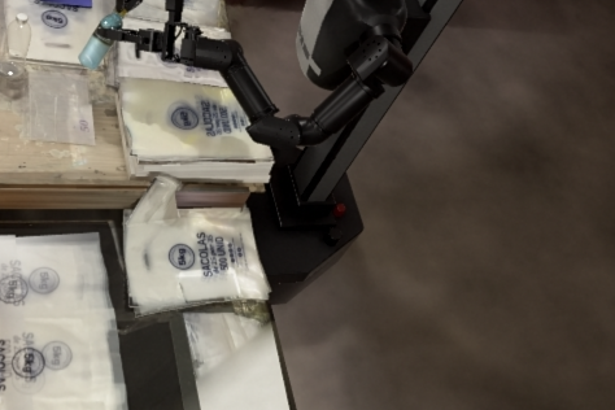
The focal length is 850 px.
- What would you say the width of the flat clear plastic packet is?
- About 0.16 m.
